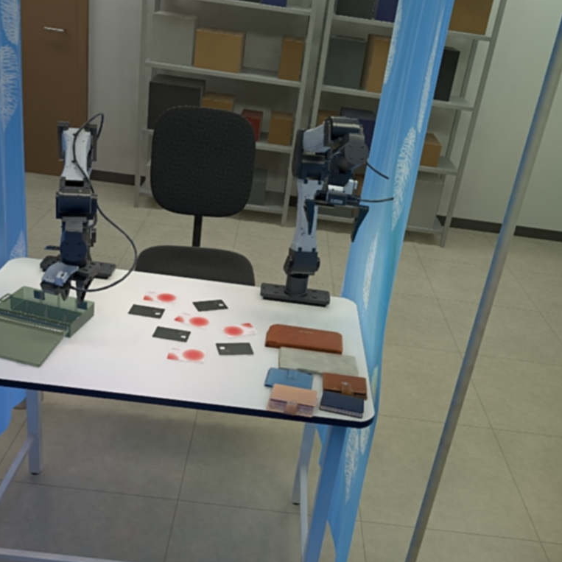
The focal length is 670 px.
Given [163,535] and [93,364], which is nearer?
[93,364]

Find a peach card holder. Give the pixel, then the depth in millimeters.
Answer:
(295,397), 1453 millimeters

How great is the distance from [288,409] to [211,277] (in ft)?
3.97

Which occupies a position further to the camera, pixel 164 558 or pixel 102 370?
pixel 164 558

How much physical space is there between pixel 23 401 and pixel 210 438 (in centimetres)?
71.0

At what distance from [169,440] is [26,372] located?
1.07 metres

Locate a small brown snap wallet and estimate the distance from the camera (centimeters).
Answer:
(337, 384), 153.1 centimeters

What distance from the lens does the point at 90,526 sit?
2034mm

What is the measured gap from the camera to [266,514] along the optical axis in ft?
7.12

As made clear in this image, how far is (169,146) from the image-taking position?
269.4 cm

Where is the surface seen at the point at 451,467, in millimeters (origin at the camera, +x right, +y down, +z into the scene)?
(634, 694, 2508)

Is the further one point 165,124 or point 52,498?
point 165,124

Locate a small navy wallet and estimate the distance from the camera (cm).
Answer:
(357,405), 146.9 cm

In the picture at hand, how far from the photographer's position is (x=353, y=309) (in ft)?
6.31

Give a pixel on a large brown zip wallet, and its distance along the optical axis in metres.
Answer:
(328,344), 1.685 metres

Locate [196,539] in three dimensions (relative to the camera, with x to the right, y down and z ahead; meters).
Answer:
(-0.257, 0.784, 2.041)

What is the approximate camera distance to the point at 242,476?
2.31 meters

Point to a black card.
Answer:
(147, 312)

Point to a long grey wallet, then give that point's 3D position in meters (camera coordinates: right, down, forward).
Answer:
(316, 365), at (0.084, 0.201, 1.599)

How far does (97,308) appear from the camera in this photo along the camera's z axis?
1734 millimetres

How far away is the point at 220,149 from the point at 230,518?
141.6cm

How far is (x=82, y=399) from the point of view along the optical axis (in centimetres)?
258.5

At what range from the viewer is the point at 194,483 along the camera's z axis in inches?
88.78
